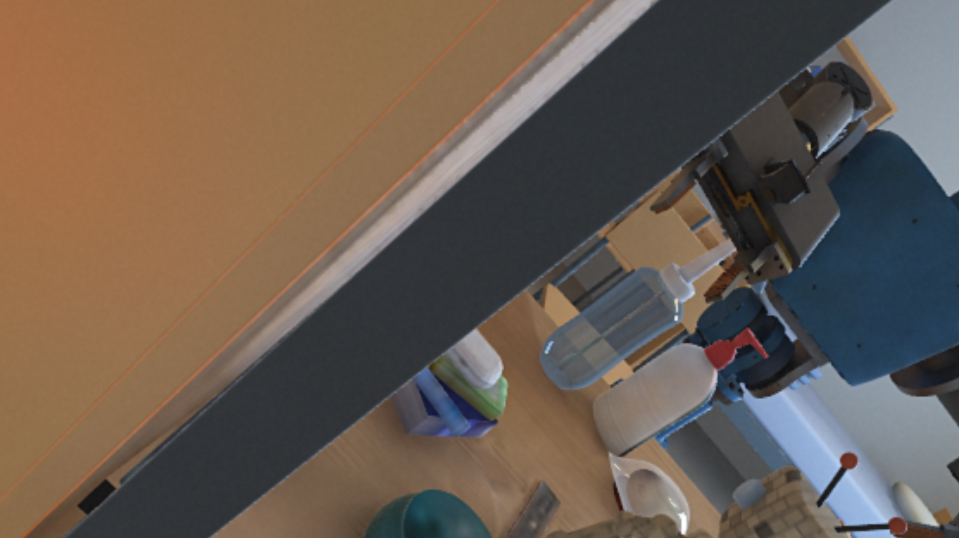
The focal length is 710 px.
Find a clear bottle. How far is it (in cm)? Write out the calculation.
Pixel: (566, 347)
Opposite edges: (548, 375), (667, 289)
Size in the image = sqrt((667 - 548)^2 + (375 - 289)^2) = 147 px
Actual size ≈ 15.4 cm
Depth = focal length * actual size / size in the image = 710 * 15.4 / 147 = 74.4 cm
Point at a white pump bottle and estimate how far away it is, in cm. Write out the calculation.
Pixel: (658, 388)
Opposite edges: (600, 434), (708, 362)
Size in the image = sqrt((708 - 600)^2 + (434 - 362)^2) = 130 px
Actual size ≈ 13.9 cm
Depth = focal length * actual size / size in the image = 710 * 13.9 / 130 = 75.9 cm
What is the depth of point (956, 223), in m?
0.882
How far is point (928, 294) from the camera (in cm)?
91.8
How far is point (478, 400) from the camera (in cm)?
53.3
